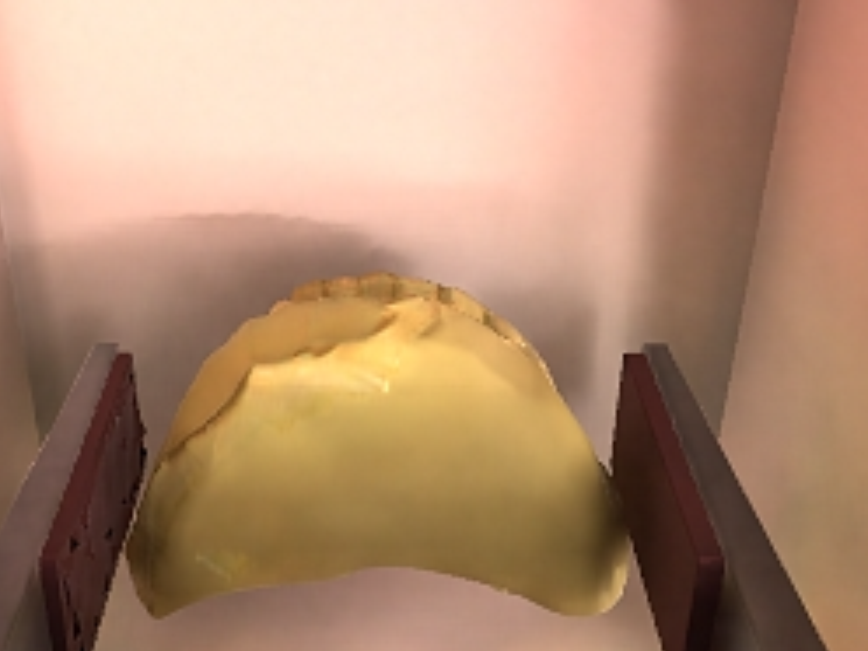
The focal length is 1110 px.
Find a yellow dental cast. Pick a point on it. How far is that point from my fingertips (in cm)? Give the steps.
Where the fingertips would meet: at (380, 409), depth ≈ 16.5 cm
Yellow dental cast: at (260, 467), depth ≈ 14.1 cm
Forward = object depth - fingertip depth = 14.1 - 16.5 = -2.4 cm
Right of the fingertips ≈ -1.5 cm
Down from the fingertips ≈ 0.4 cm
Distance = √(forward² + right² + down²) = √((-2.4)² + (-1.5)² + 0.4²) = 2.9 cm
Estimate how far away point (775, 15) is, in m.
0.156
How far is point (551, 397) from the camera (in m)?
0.141
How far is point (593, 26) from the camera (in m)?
0.157
